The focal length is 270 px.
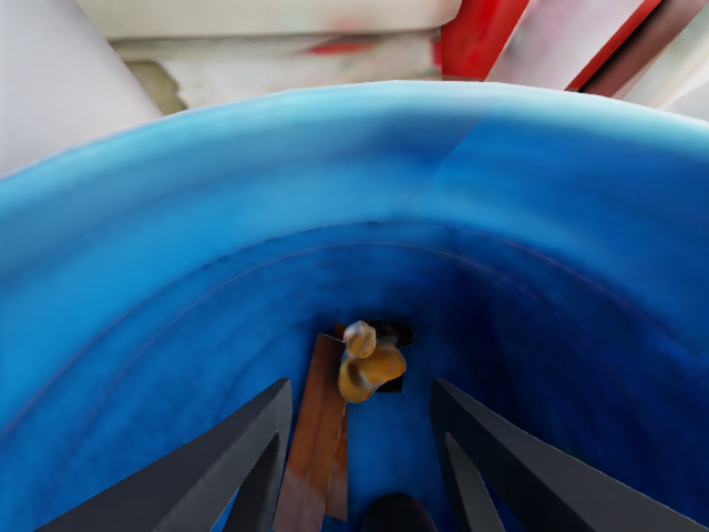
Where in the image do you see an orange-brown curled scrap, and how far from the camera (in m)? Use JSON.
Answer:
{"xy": [380, 358], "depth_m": 0.125}

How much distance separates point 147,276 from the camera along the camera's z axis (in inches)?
2.13

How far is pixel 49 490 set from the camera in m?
0.076

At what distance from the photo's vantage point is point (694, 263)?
1.96 inches

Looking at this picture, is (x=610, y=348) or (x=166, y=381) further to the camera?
(x=166, y=381)

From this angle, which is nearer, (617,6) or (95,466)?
(95,466)

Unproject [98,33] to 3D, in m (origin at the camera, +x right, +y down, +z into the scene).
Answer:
(-0.073, -0.066, 0.078)

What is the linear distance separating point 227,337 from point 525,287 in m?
0.129

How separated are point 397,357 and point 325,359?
0.038m

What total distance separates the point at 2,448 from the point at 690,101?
0.226m

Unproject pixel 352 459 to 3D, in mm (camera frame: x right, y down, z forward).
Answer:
(-1, 98, 138)

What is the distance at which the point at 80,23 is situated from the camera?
0.069 m

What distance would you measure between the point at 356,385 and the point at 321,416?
2.8 centimetres

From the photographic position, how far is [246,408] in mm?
61

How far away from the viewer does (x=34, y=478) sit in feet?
0.229

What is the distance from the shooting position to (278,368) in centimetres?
14.7

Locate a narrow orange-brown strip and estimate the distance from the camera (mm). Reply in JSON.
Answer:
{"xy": [338, 492], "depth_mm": 130}

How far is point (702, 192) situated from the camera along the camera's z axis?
38 millimetres

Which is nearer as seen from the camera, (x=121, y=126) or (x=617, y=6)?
(x=121, y=126)
